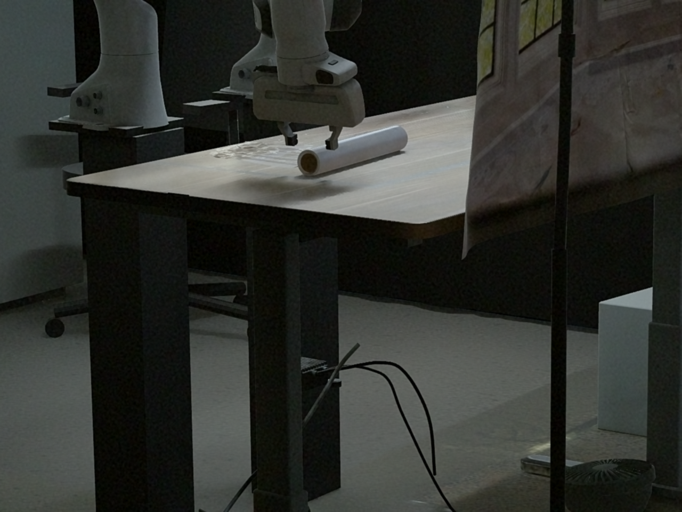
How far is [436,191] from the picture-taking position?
350.0cm

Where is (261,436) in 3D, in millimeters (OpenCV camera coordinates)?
(-129, 291, 3522)

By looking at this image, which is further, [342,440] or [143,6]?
[342,440]

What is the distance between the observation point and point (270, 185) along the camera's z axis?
11.710 feet

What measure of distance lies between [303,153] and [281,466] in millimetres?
532

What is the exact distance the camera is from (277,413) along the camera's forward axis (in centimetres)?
349.3

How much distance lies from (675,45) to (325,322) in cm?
119.0

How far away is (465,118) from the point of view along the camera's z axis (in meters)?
4.305

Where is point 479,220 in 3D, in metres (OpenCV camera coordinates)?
(0.214, -0.055, 3.348)

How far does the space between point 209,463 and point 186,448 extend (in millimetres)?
656

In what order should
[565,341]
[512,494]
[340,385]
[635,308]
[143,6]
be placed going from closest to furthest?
[565,341] < [143,6] < [340,385] < [512,494] < [635,308]

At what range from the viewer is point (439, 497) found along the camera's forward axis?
4.739 metres

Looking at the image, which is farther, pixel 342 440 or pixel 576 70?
pixel 342 440

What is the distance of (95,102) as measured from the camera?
4182mm

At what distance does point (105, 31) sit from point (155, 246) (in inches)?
16.64

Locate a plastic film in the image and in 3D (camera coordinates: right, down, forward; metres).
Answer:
(309,156), at (-0.054, -0.168, 3.683)

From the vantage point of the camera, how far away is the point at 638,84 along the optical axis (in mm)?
3709

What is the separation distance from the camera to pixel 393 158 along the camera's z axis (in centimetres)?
383.1
